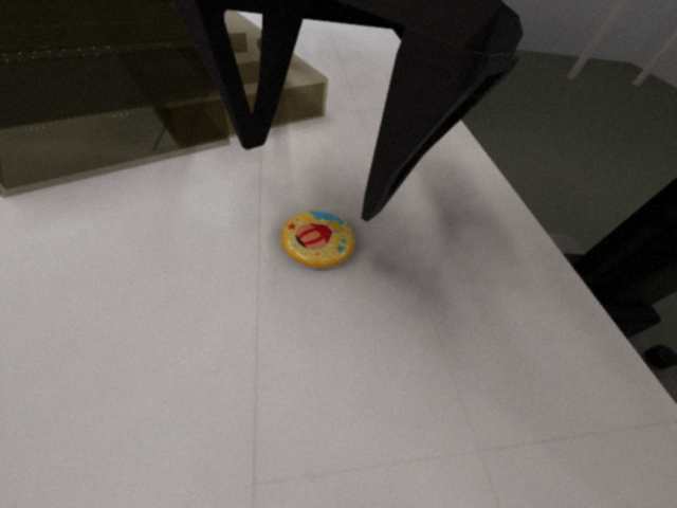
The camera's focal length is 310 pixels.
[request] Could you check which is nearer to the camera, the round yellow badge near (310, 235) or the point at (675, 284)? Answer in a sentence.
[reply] Between the point at (675, 284) and the round yellow badge near (310, 235), the nearer to the camera turns out to be the round yellow badge near (310, 235).
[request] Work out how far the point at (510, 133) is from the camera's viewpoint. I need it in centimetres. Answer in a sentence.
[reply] The estimated depth of the point at (510, 133) from the camera is 159.7 cm.
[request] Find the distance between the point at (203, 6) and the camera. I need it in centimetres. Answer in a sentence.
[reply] Measured from the camera, the point at (203, 6) is 11.0 cm away.
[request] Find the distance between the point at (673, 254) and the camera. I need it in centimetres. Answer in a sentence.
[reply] Relative to the camera, the point at (673, 254) sits at a depth of 46.8 cm.
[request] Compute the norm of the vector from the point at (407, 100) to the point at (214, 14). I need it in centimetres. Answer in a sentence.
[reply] The vector from the point at (407, 100) to the point at (214, 14) has a length of 8.6 cm.
